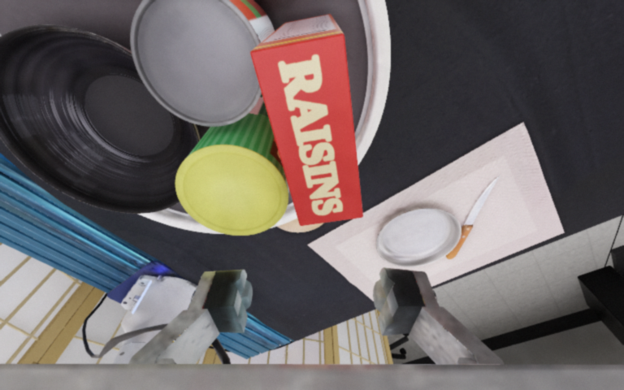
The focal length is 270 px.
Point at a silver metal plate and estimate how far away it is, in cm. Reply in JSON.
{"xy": [408, 249], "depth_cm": 57.7}
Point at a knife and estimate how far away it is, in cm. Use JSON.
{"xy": [468, 227], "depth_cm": 52.7}
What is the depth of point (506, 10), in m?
0.33
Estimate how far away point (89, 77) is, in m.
0.21
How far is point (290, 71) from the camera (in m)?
0.10
